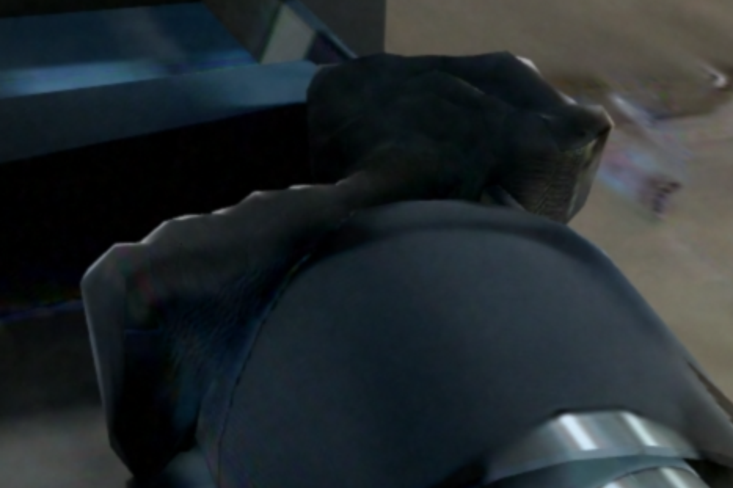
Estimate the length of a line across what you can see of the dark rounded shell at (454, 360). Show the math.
Physical size ≈ 12.8 cm
Edge pixels: (202, 401), (668, 327)
Apparent size = √((668 − 202)² + (401 − 327)²) = 472 px
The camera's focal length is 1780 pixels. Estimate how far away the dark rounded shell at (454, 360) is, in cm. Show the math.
Depth = focal length × physical size ÷ apparent size = 1780 × 12.8 ÷ 472 = 48.3 cm
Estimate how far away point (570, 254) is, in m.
0.52
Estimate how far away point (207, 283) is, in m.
0.46
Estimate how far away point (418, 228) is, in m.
0.51
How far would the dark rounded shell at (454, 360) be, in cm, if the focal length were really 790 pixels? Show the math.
Depth = focal length × physical size ÷ apparent size = 790 × 12.8 ÷ 472 = 21.4 cm
